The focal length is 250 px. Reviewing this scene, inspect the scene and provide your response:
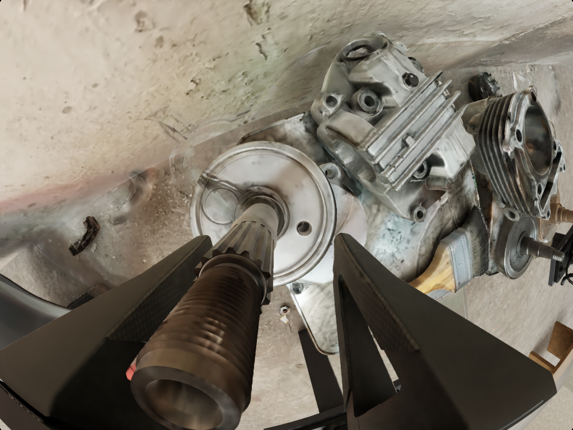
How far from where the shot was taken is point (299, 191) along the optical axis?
6.23 inches

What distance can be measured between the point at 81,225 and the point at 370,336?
2.017 ft

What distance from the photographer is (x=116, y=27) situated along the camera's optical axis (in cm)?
8.4

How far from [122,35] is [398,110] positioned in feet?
0.608

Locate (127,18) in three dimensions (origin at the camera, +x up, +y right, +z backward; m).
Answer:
(0.106, -0.085, -0.082)

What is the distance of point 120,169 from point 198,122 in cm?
16.3

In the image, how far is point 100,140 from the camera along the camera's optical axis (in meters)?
0.204

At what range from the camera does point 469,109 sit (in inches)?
9.81

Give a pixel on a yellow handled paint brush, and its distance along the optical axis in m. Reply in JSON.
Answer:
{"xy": [458, 267], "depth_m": 0.214}

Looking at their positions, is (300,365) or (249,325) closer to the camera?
(249,325)

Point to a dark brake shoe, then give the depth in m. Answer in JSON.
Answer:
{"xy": [76, 248], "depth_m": 0.393}

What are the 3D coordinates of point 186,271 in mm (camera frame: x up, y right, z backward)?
(-16, -29, -66)

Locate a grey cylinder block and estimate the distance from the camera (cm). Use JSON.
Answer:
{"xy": [501, 127], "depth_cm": 14.7}

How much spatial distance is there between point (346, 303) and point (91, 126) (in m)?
0.247

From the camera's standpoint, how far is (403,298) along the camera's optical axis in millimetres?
45

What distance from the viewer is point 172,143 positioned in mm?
352

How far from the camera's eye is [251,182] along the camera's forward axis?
0.156 metres

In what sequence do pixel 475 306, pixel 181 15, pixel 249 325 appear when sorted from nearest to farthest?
pixel 249 325 → pixel 181 15 → pixel 475 306

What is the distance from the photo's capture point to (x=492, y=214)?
0.768 feet

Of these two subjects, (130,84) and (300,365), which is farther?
(300,365)
